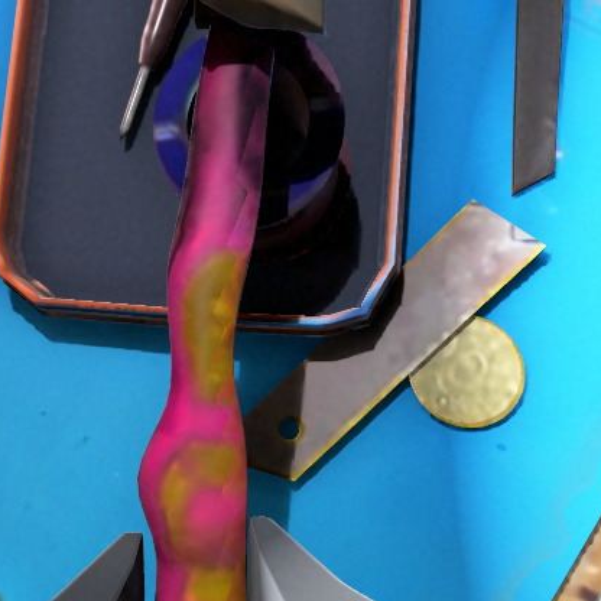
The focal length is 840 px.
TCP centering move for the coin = Right 62 mm, then up 2 mm
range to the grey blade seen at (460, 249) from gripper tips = 95 mm
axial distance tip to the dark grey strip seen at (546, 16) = 93 mm
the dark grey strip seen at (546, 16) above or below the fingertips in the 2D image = Above
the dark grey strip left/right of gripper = Right
